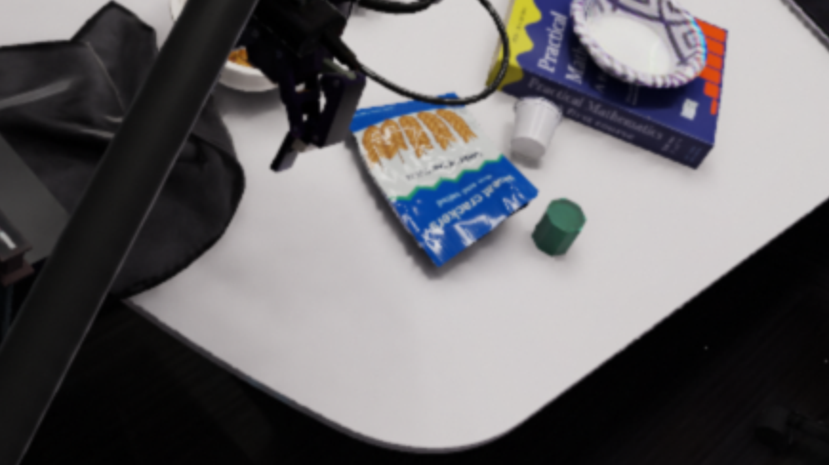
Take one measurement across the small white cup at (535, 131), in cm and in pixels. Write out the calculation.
Actual size ≈ 6.1 cm
Opposite edges: (534, 159), (538, 97)
Size in the image = sqrt((538 - 534)^2 + (159 - 97)^2) = 62 px
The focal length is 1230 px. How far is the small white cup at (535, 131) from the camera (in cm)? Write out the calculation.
Depth = focal length * actual size / size in the image = 1230 * 6.1 / 62 = 121.0 cm
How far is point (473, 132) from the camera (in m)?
1.173
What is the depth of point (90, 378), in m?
1.713
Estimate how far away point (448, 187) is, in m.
1.127
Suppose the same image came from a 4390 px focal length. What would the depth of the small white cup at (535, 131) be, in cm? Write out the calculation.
Depth = focal length * actual size / size in the image = 4390 * 6.1 / 62 = 431.9 cm
